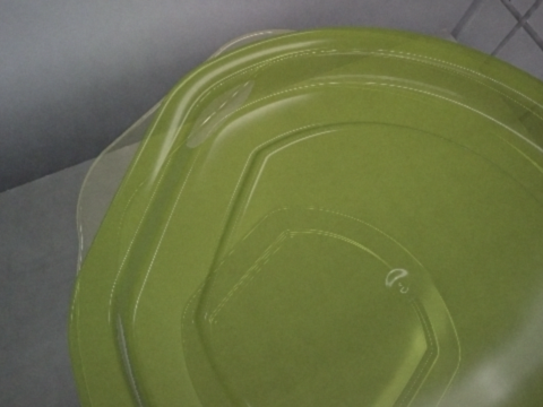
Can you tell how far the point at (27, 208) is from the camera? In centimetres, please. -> Maybe 13.9cm.
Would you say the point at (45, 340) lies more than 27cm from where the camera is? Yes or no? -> No.
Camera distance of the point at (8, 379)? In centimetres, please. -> 12.2cm or so.
